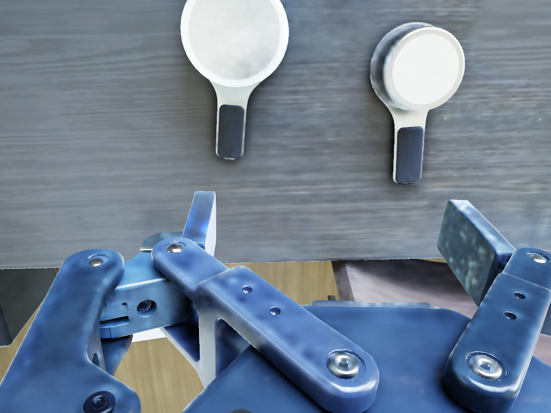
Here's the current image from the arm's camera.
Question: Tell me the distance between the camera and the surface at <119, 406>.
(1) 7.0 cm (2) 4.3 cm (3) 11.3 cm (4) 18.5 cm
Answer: (1) 7.0 cm

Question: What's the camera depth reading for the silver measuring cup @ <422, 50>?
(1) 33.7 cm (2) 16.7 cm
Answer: (1) 33.7 cm

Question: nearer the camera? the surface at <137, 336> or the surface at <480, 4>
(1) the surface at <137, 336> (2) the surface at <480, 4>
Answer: (2) the surface at <480, 4>

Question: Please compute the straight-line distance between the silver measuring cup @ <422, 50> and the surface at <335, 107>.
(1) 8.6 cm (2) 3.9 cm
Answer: (1) 8.6 cm

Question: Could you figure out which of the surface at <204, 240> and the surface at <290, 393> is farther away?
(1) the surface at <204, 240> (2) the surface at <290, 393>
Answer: (1) the surface at <204, 240>

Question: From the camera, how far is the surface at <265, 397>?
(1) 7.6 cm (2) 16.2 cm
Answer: (1) 7.6 cm

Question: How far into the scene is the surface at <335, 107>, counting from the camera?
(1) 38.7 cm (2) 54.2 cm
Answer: (1) 38.7 cm

